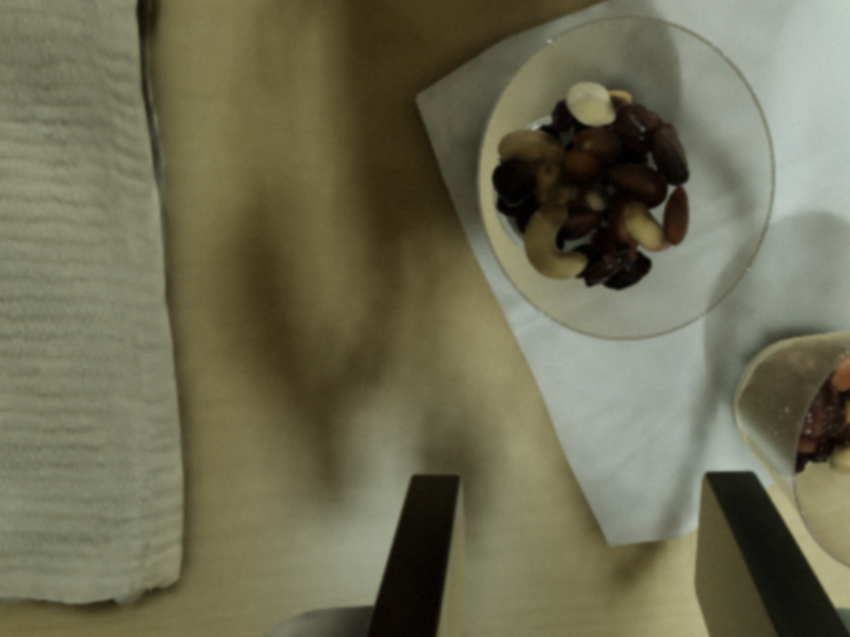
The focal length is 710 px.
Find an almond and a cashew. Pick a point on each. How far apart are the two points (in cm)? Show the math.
Almond: pixel (676, 220), depth ≈ 23.0 cm
Cashew: pixel (535, 249), depth ≈ 23.0 cm
Offset in the image plane ≈ 4.6 cm
Depth offset = 23.0 - 23.0 = 0.0 cm
Total distance = √(offset in the image plane² + depth offset²) = √(4.6² + 0.0²) = 4.6 cm
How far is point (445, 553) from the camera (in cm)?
8.3
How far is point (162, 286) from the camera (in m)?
0.233
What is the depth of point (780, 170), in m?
0.283
